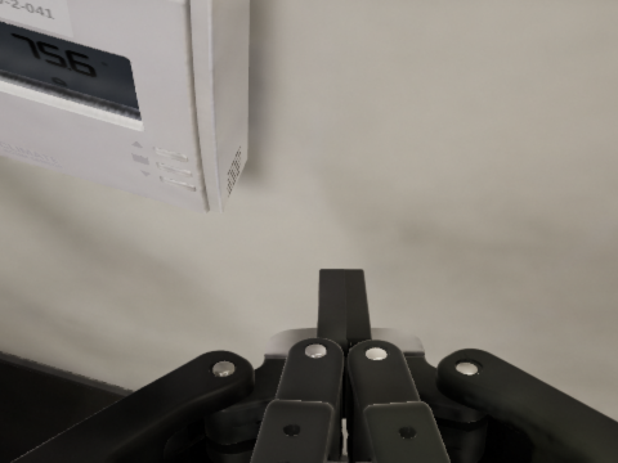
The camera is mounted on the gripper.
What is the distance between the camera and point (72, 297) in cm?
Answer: 56.2 centimetres
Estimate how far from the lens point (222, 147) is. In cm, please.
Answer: 19.9 centimetres
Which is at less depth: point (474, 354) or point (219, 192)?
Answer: point (474, 354)
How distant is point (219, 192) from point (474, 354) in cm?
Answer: 10.0 centimetres
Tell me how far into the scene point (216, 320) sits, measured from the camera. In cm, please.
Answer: 49.5 centimetres
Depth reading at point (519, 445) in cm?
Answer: 14.7 centimetres
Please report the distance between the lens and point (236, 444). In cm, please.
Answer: 15.2 centimetres
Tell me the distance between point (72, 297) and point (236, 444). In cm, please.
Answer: 44.2 centimetres
